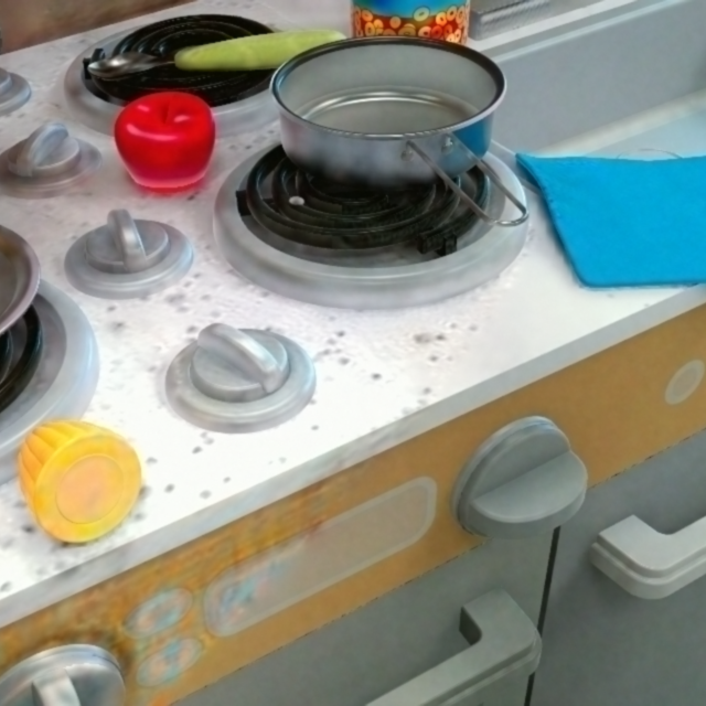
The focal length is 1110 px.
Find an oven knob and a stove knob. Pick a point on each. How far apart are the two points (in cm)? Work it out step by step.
Oven knob: pixel (533, 470), depth ≈ 42.7 cm
Stove knob: pixel (61, 150), depth ≈ 52.4 cm
Difference in the image plane ≈ 24.1 cm
Depth difference = 52.4 - 42.7 = 9.7 cm
Total distance = sqrt(difference in the image plane^2 + depth difference^2) = sqrt(24.1^2 + 9.7^2) = 26.0 cm
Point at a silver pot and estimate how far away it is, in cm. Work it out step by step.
Position in the image: (408, 103)
Edge pixels: (270, 82), (491, 138)
Apparent span = sqrt((491 - 270)^2 + (138 - 82)^2) = 228 px
True span ≈ 9.7 cm
Depth = focal length * true span / apparent span = 1110 * 9.7 / 228 = 47.2 cm
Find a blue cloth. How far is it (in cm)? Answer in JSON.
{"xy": [676, 223], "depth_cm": 44.4}
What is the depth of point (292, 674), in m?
0.44
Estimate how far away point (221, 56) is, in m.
0.55
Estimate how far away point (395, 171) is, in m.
0.45
